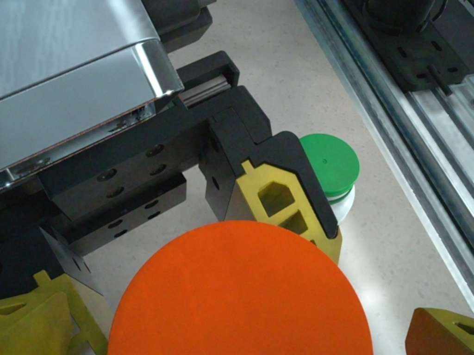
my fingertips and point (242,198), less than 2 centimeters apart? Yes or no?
no
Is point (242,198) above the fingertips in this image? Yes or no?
yes
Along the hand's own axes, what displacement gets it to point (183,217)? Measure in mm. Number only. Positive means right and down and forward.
(-47, 94, 199)
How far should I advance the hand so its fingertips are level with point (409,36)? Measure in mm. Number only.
380
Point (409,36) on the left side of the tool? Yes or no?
no
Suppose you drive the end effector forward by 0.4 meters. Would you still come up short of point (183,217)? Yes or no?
no
